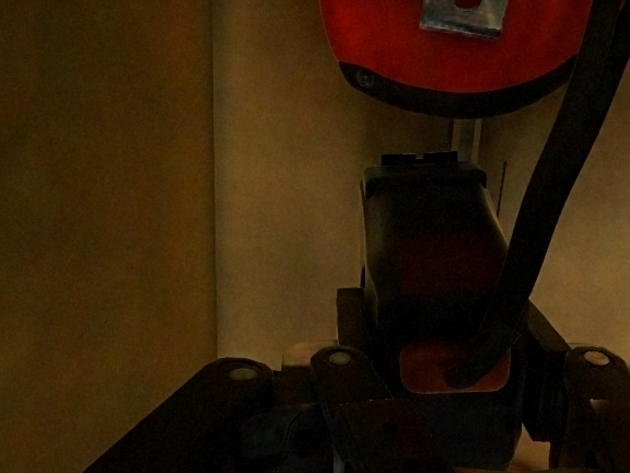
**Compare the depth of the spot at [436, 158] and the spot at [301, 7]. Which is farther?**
the spot at [301, 7]

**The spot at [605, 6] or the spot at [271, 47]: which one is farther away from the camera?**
the spot at [271, 47]

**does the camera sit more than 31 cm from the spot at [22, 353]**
no

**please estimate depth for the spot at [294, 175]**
22.5 cm

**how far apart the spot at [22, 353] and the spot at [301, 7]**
13.7 cm

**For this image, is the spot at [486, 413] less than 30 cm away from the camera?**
yes

